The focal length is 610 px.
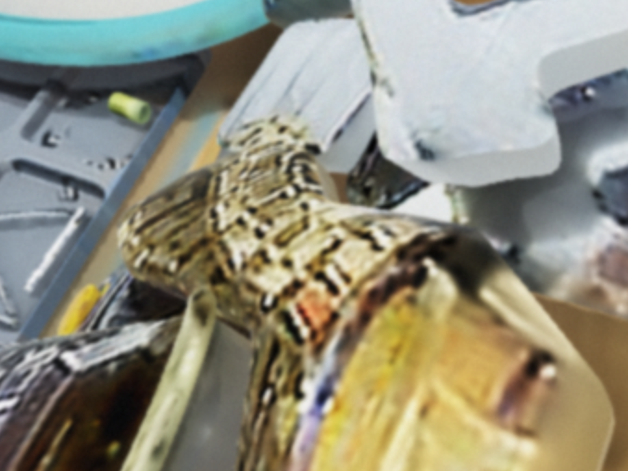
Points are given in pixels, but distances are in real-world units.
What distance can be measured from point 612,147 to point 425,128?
0.112 ft

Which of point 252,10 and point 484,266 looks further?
point 252,10

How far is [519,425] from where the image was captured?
0.04 metres

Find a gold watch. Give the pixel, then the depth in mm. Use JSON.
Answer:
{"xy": [460, 379], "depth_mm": 47}

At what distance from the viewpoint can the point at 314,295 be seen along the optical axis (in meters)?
0.06

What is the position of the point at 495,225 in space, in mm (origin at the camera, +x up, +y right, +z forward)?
(1, 21, 69)

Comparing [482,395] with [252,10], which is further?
[252,10]

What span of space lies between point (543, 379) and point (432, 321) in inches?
0.40

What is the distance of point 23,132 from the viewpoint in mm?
122

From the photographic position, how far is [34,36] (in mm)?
115

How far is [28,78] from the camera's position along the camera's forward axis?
131mm

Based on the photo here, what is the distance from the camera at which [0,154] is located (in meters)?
0.12

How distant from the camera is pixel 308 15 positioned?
10.2cm

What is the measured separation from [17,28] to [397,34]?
0.260 feet

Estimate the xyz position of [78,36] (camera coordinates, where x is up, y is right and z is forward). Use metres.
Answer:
(0.032, -0.038, 0.114)

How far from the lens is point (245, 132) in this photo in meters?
0.09

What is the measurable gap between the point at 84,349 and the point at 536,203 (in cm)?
5.1
